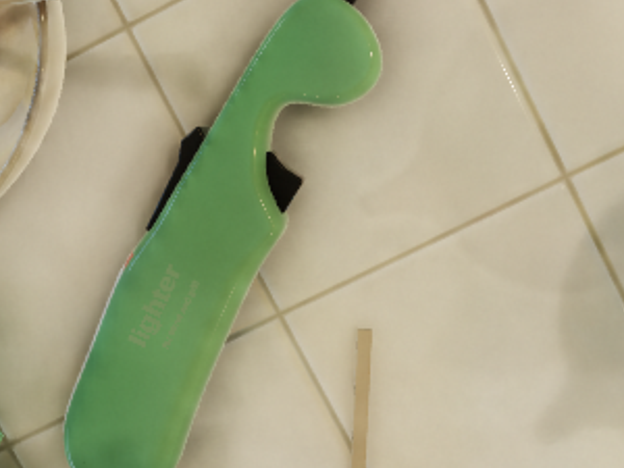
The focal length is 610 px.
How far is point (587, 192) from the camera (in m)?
0.21
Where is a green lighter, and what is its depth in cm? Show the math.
Location: (215, 177)
Opposite edges: (168, 181), (278, 239)
Apparent size = √((278 - 168)² + (239 - 181)²) = 124 px
Physical size ≈ 4.0 cm
Depth = focal length × physical size / apparent size = 610 × 4.0 / 124 = 19.7 cm
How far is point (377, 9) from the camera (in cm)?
20.6
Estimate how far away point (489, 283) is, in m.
0.21
